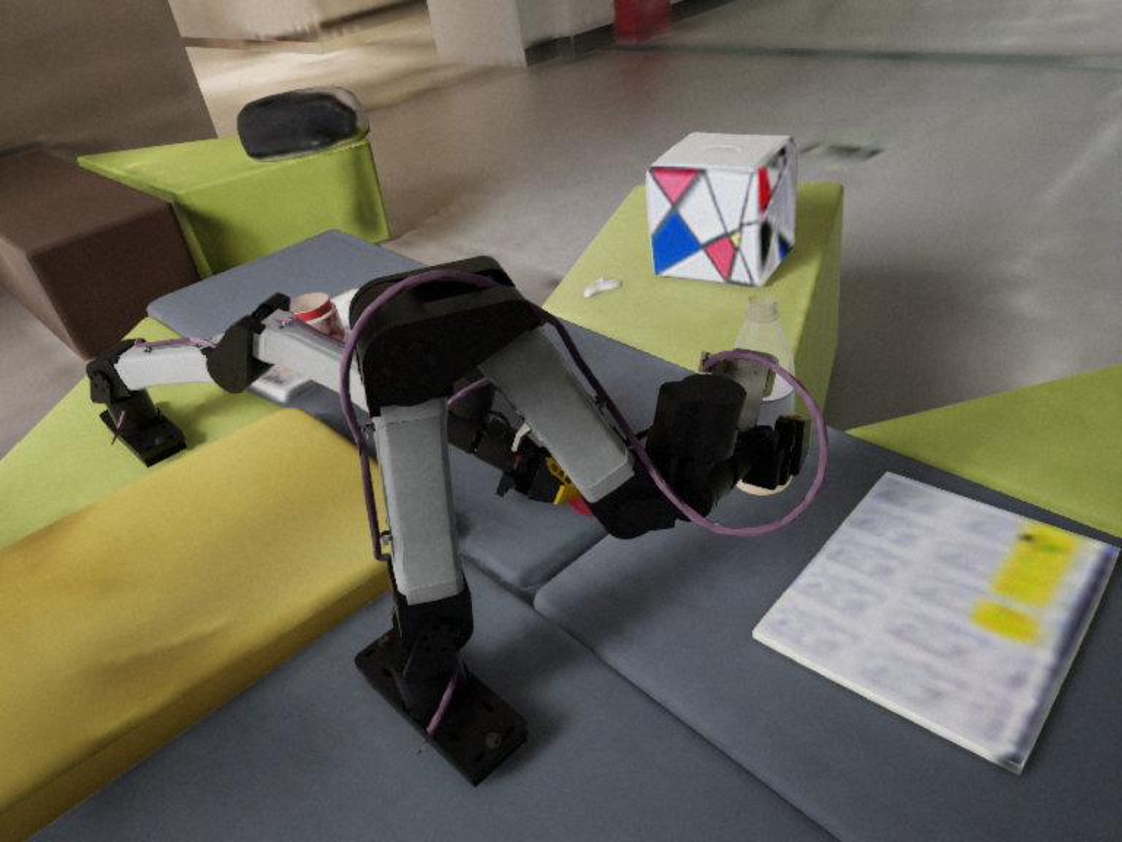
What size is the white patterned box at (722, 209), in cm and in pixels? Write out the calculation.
Real span ≈ 27.1 cm
Opposite edges: (647, 206), (795, 213)
Span in pixels = √((795 - 647)² + (213 - 206)²) = 148 px
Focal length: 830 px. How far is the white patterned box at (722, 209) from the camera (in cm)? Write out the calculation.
Distance from the camera = focal length × real span / span in pixels = 830 × 27.1 / 148 = 152.0 cm
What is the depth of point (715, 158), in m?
1.40
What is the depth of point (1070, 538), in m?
0.86
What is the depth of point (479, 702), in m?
0.77
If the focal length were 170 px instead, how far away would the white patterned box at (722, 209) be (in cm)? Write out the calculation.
Distance from the camera = focal length × real span / span in pixels = 170 × 27.1 / 148 = 31.1 cm
